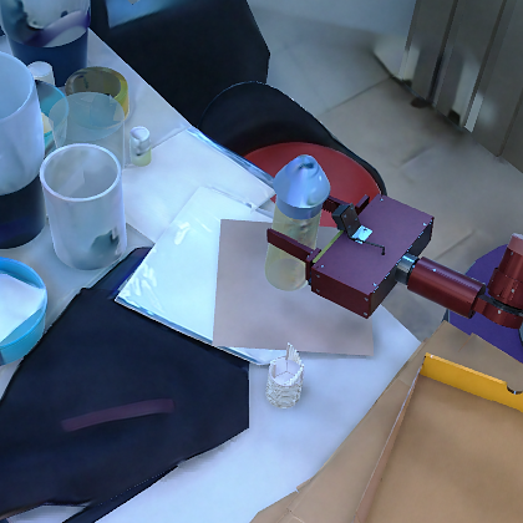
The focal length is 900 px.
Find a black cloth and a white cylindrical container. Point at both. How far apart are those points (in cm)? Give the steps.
Black cloth: at (65, 437), depth: about 106.3 cm
White cylindrical container: at (90, 176), depth: about 123.3 cm
Offset in the image plane: about 33.2 cm
Depth offset = 123.3 - 106.3 = 17.0 cm
Total distance = sqrt(offset in the image plane^2 + depth offset^2) = sqrt(33.2^2 + 17.0^2) = 37.3 cm
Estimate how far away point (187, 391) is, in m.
1.131
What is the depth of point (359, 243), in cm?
111.4
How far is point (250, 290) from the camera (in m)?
1.246
